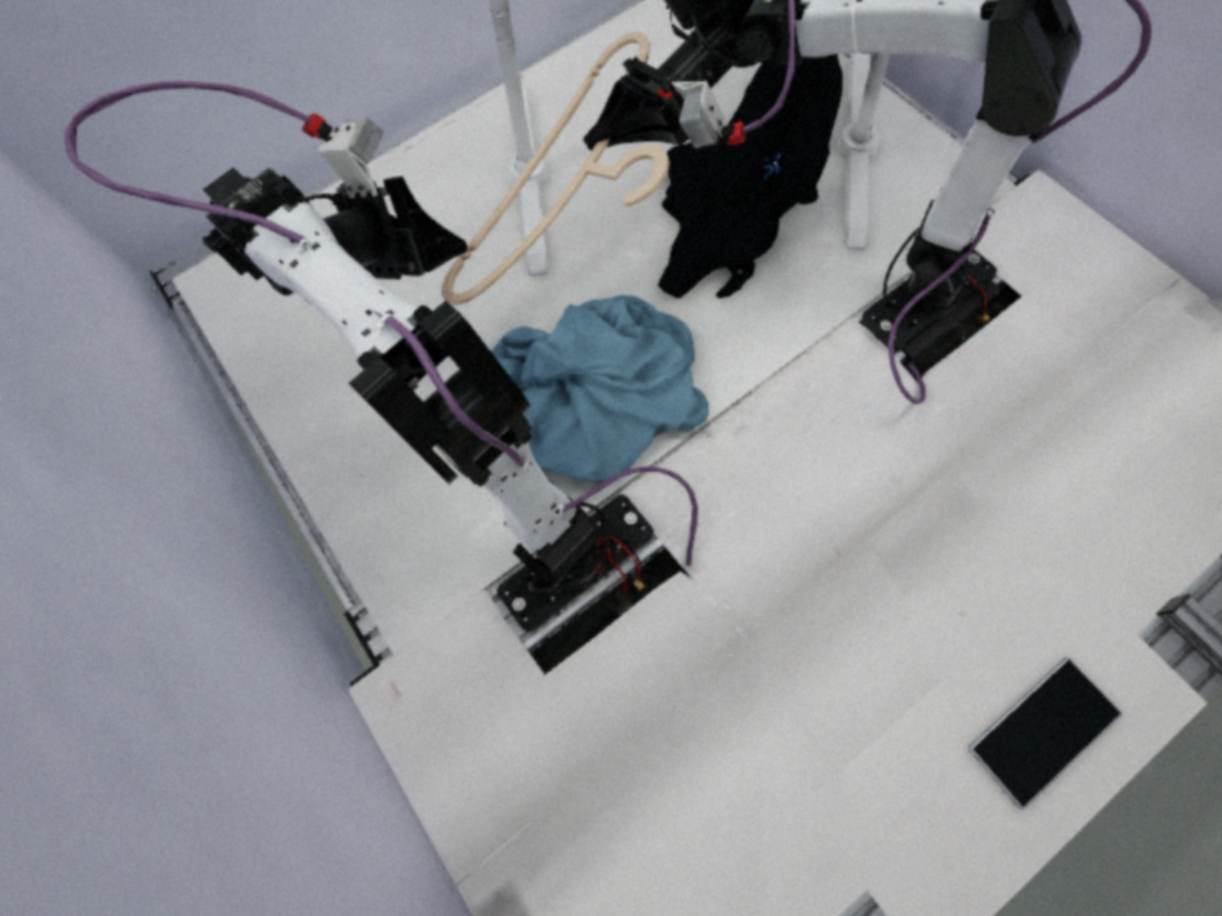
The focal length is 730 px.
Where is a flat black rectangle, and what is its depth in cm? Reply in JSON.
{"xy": [1027, 763], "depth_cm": 79.0}
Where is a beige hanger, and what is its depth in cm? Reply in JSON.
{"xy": [660, 159], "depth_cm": 77.4}
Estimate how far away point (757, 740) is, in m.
0.825
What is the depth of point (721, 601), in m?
0.888
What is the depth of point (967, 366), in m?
0.990
